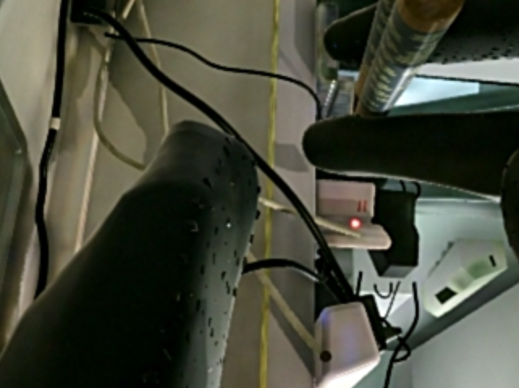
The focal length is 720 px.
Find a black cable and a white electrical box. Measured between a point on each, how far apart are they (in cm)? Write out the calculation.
Black cable: pixel (262, 262), depth ~ 55.6 cm
White electrical box: pixel (351, 351), depth ~ 58.3 cm
Offset in the image plane ~ 10.5 cm
Depth offset = 58.3 - 55.6 = 2.7 cm
Straight-line distance = sqrt(offset in the image plane**2 + depth offset**2) = sqrt(10.5**2 + 2.7**2) = 10.8 cm
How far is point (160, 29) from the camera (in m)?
0.783
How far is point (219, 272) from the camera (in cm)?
7.6
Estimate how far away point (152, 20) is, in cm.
78.7
